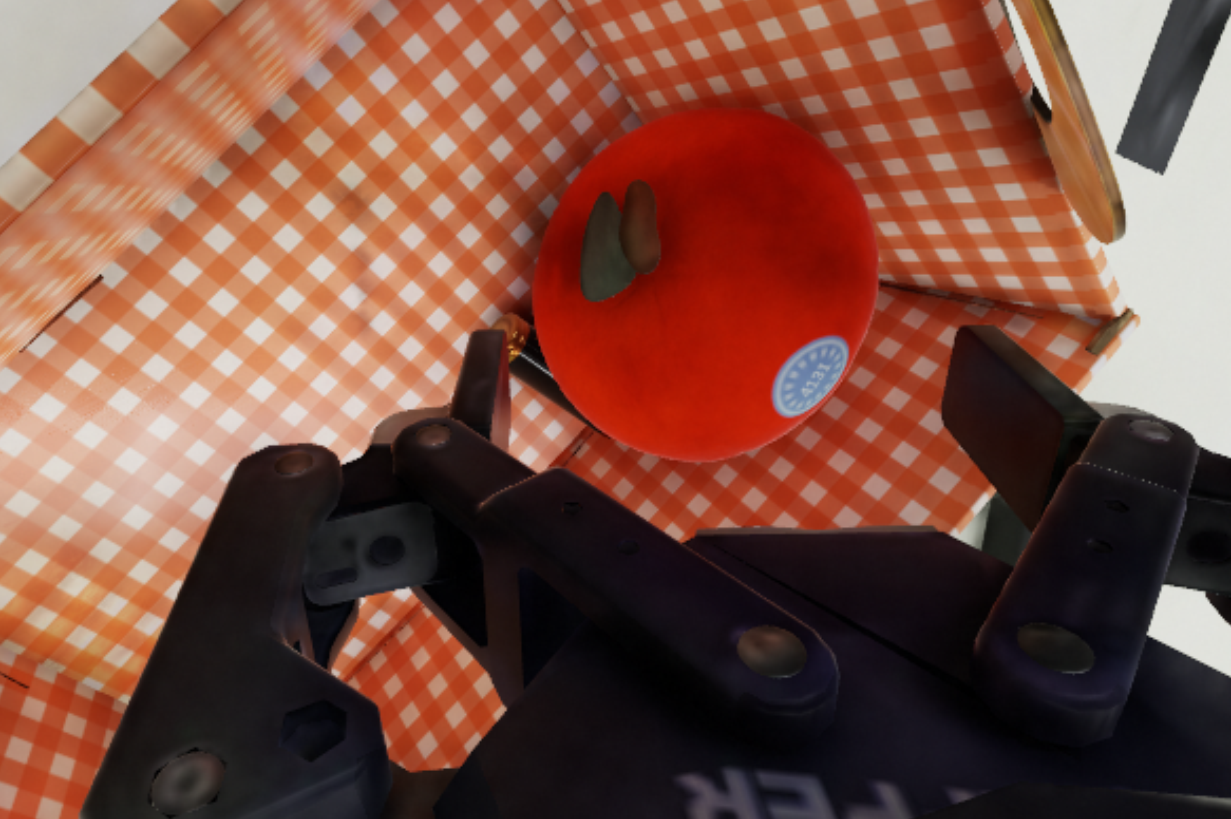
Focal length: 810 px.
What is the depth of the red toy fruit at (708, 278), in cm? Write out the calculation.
Actual span ≈ 8.0 cm
Opposite edges: (578, 409), (833, 154)
Apparent span = √((833 − 578)² + (409 − 154)²) = 361 px
Distance = focal length × actual span ÷ apparent span = 810 × 8.0 ÷ 361 = 18.0 cm
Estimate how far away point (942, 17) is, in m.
0.149
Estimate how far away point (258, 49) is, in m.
0.121
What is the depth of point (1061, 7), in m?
0.291
